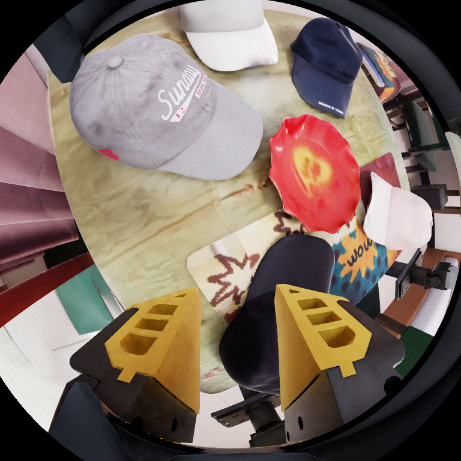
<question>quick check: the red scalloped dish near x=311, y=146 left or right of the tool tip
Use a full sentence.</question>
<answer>In the photo, the red scalloped dish near x=311, y=146 is found to the right of the gripper.</answer>
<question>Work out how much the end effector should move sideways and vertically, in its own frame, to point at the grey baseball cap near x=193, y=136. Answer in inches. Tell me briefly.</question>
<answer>It's 2.0 inches to the left and 3.2 inches up.</answer>
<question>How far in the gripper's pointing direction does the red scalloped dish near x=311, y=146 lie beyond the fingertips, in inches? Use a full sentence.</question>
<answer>The forward distance from the fingertips along the gripper's axis to the red scalloped dish near x=311, y=146 is 10.1 inches.</answer>
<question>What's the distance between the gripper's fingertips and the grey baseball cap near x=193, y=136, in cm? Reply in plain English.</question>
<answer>Straight-line range from the fingertips to the grey baseball cap near x=193, y=136: 18.5 centimeters.</answer>
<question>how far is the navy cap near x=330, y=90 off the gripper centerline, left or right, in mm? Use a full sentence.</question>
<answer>The lateral offset of the navy cap near x=330, y=90 from the gripper fingertips is 187 millimeters to the right.</answer>
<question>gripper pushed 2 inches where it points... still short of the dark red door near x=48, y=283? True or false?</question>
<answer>true</answer>
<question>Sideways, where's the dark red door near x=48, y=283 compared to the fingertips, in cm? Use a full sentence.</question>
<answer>The side offset from the fingertips to the dark red door near x=48, y=283 works out to 39.5 centimeters to the left.</answer>
